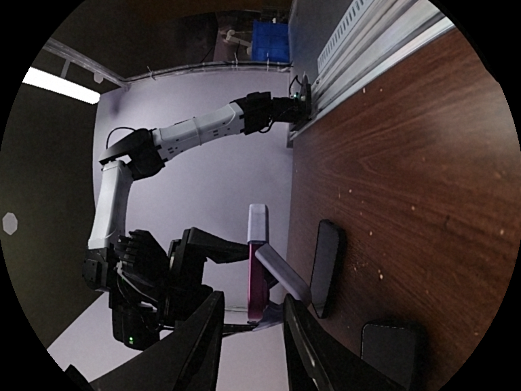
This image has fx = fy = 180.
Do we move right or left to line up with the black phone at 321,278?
right
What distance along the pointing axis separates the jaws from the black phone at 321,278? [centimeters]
around 12.5 cm
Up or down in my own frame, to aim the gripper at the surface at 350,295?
down
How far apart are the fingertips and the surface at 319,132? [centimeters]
around 31.0 cm
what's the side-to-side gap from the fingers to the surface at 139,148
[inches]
8.8 in to the left
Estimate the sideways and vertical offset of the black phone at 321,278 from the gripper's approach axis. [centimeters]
9.5 cm to the right, 11.8 cm down
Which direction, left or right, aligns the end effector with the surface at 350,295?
right
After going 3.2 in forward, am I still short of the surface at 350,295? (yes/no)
no
